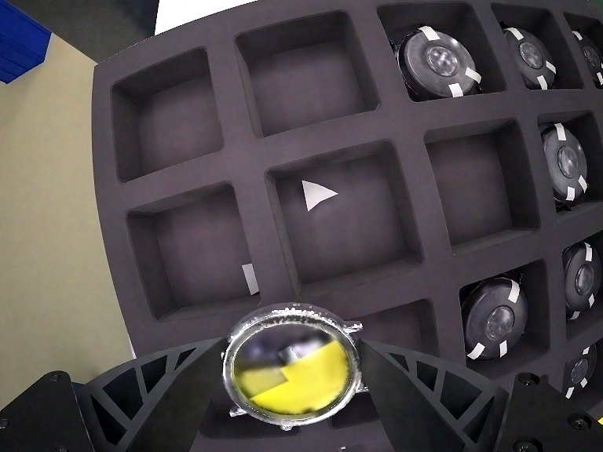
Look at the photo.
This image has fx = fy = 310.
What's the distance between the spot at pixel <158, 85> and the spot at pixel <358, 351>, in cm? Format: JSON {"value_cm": 18.2}
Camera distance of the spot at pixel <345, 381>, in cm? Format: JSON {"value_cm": 10.9}
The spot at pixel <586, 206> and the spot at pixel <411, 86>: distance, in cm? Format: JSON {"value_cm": 14.2}
